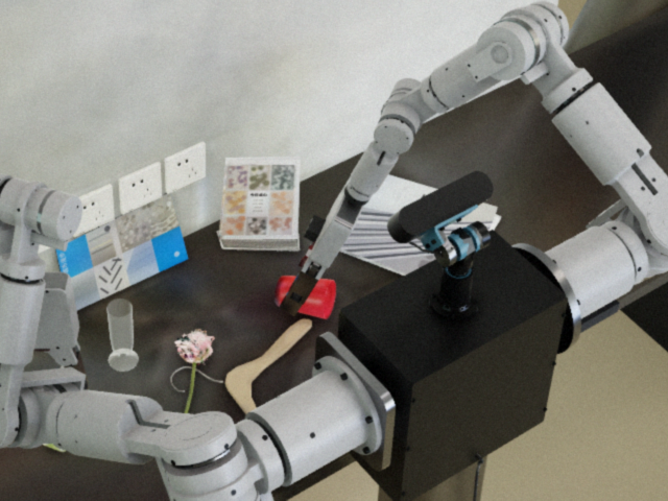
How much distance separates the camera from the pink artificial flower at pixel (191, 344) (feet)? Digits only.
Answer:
10.0
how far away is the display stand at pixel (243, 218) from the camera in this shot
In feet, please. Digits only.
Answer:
10.6
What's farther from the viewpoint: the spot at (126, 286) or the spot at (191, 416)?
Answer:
spot at (126, 286)
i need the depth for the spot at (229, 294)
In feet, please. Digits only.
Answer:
10.5
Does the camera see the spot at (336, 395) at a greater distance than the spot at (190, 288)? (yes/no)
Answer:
no
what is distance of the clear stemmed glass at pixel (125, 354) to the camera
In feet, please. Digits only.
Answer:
9.9
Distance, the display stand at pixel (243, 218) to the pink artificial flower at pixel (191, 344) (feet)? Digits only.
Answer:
1.1
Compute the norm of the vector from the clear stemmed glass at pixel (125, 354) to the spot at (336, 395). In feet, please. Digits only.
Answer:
2.6
